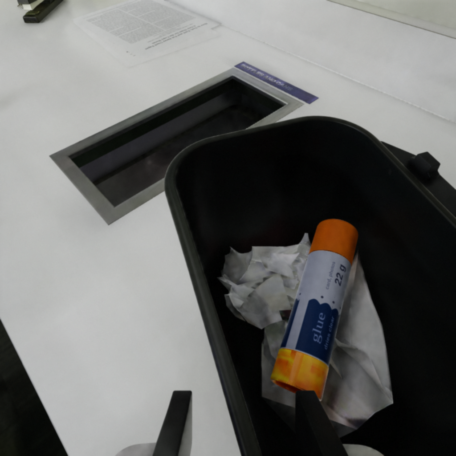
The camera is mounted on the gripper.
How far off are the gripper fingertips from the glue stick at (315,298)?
7.5 cm
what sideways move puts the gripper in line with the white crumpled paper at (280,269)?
3.1 cm to the right
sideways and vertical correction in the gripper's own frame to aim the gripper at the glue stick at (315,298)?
4.2 cm to the right, 3.3 cm up
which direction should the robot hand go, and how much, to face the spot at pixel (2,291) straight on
23.2 cm to the left, 0.8 cm up
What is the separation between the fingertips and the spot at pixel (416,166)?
15.2 cm
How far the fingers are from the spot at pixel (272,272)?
16.3 cm
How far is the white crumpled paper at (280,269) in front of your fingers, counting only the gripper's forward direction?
10.2 cm
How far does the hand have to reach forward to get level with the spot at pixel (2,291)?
19.2 cm
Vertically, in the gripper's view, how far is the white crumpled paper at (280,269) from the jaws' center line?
4.2 cm up
